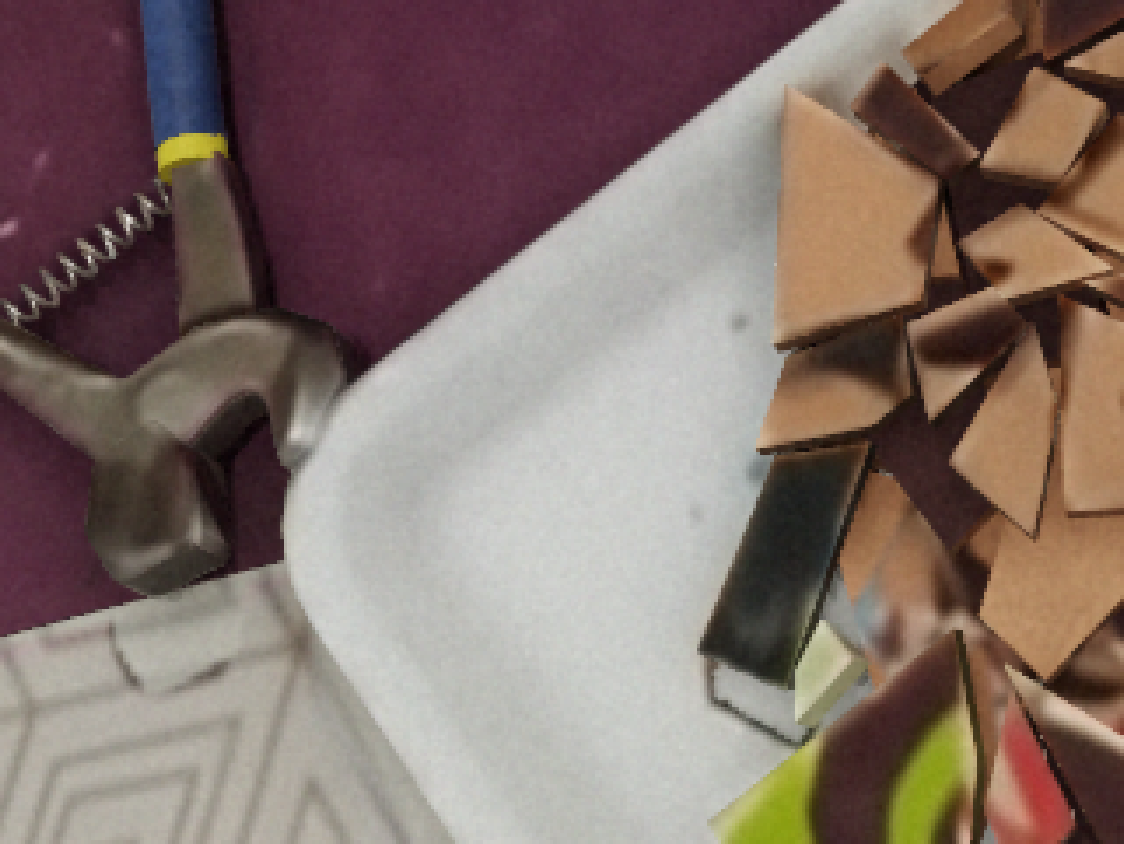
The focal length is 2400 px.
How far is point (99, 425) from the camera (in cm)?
42.1
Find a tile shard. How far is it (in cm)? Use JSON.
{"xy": [1031, 148], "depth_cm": 39.2}
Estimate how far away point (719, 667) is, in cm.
39.5
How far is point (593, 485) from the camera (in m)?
0.409
